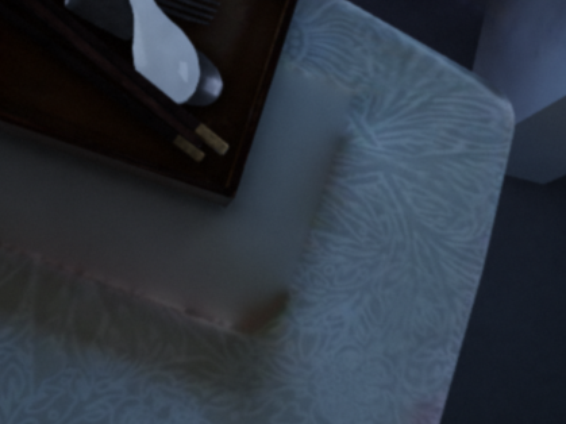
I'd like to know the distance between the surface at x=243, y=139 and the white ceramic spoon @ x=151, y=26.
about 4.0 inches

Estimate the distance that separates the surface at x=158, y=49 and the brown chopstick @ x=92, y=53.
about 2.4 inches

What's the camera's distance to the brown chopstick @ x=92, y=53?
about 17.9 inches

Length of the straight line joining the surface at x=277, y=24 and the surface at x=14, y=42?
about 7.1 inches

